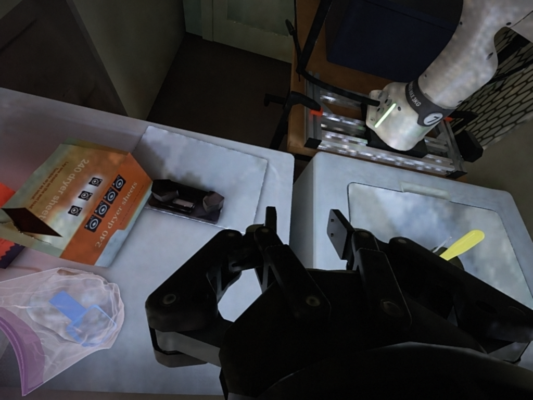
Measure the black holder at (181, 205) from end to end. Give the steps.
Real size ≈ 13.5 cm
Opposite edges: (151, 191), (221, 209)
Size in the image = √((221 − 151)² + (209 − 191)²) = 72 px
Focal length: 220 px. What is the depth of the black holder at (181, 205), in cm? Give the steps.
Distance = focal length × real size / size in the image = 220 × 13.5 / 72 = 41.2 cm
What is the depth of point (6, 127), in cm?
44.6
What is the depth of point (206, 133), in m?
1.65
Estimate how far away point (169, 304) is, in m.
0.07
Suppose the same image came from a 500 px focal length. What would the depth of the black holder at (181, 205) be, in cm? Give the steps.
Distance = focal length × real size / size in the image = 500 × 13.5 / 72 = 93.8 cm
